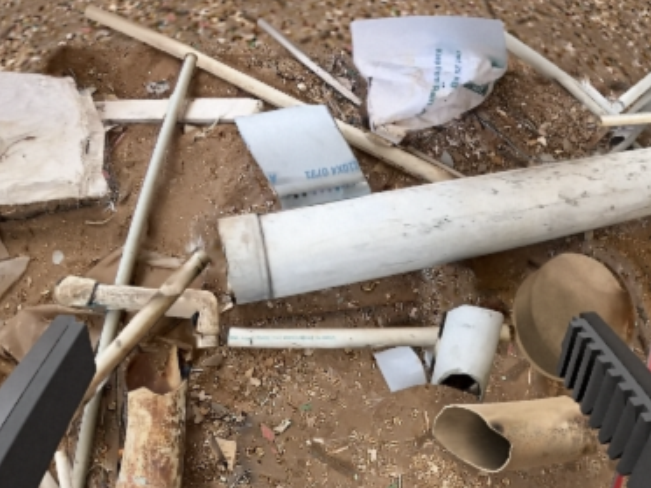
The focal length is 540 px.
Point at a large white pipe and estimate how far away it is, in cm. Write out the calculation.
Pixel: (606, 181)
Edge pixels: (504, 171), (516, 246)
Size in pixels = √((516 − 504)² + (246 − 171)²) = 76 px
Actual size ≈ 10.9 cm
Distance = focal length × actual size ÷ size in pixels = 540 × 10.9 ÷ 76 = 77.4 cm
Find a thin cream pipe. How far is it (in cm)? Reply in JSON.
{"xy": [368, 334], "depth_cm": 70.5}
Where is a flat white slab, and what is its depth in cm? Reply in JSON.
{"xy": [44, 123], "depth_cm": 81.8}
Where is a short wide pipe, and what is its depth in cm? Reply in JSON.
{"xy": [471, 361], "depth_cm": 62.6}
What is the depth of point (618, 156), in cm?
75.8
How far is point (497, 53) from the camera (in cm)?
89.8
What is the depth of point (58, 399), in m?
0.079
